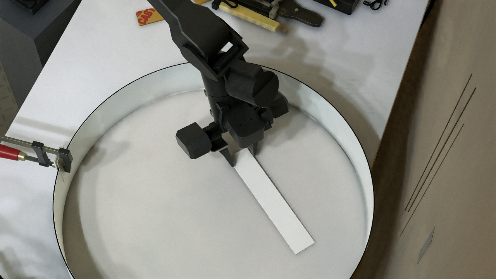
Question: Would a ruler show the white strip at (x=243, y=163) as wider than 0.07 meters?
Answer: No.

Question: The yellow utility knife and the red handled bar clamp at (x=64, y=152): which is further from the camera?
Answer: yellow utility knife

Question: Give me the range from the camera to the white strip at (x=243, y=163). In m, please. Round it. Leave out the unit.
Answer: 1.6

